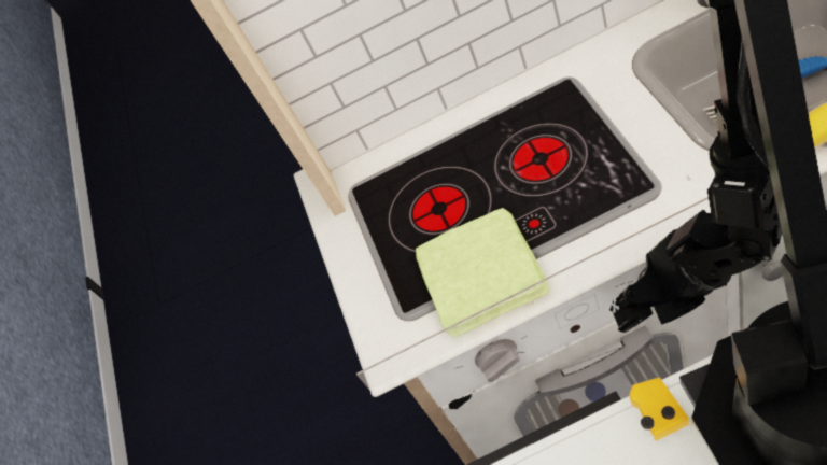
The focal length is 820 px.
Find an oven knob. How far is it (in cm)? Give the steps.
Location: (504, 358)
Edges: (481, 370), (515, 343)
Size in the image = sqrt((515 - 481)^2 + (370 - 343)^2) = 43 px
True size ≈ 4.2 cm
Depth = focal length * true size / size in the image = 820 * 4.2 / 43 = 80.1 cm
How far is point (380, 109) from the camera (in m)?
0.918
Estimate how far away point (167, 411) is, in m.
1.490
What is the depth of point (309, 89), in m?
0.867
